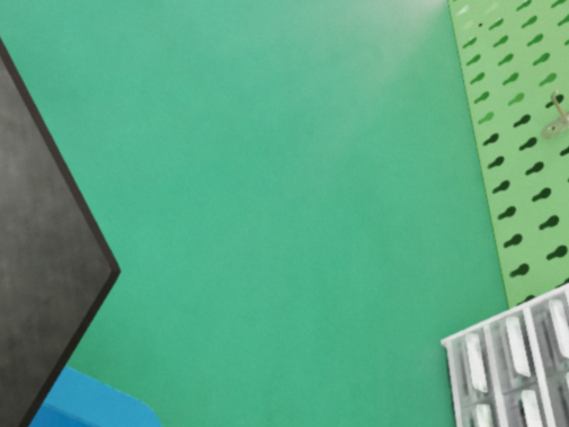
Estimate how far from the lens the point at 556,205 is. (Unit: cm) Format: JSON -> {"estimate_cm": 98.3}
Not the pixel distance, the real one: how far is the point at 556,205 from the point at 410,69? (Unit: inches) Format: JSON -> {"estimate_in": 11.1}
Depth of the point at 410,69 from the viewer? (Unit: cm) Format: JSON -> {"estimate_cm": 111.0}
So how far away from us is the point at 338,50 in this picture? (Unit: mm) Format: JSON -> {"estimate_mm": 946}
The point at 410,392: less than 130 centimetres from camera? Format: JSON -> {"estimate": true}
